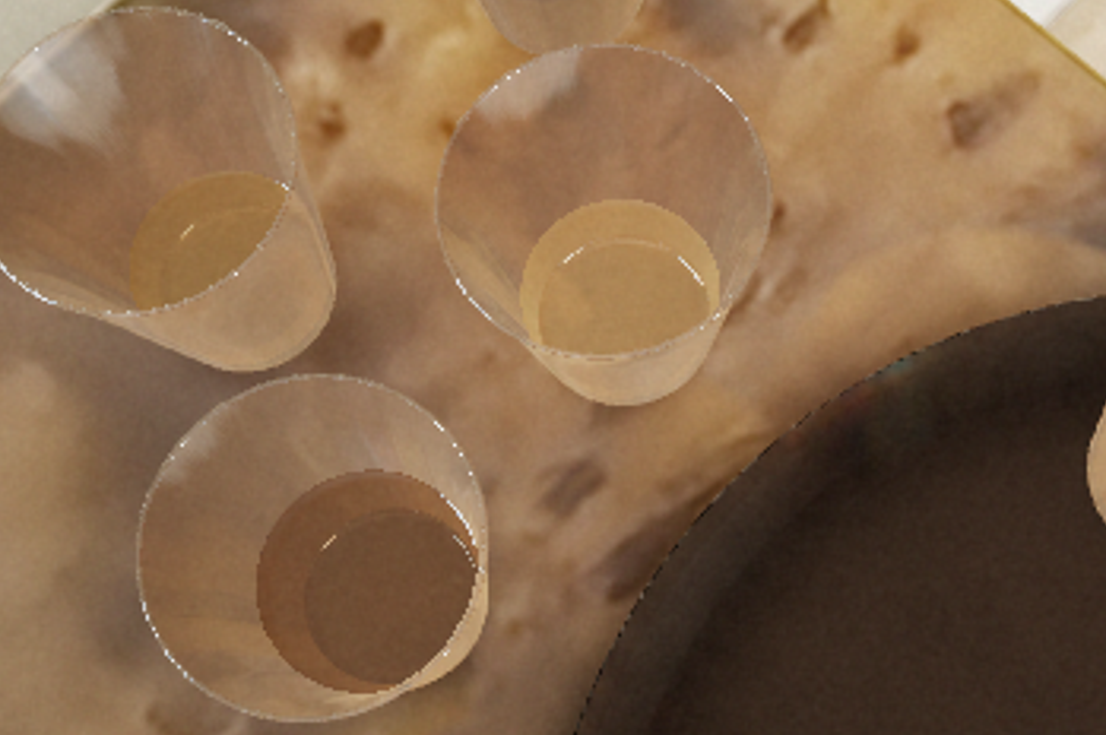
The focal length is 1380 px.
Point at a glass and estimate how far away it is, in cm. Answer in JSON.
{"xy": [160, 232], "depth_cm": 38.5}
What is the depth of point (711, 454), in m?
0.391
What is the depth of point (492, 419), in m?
0.394
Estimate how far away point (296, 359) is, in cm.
39.9
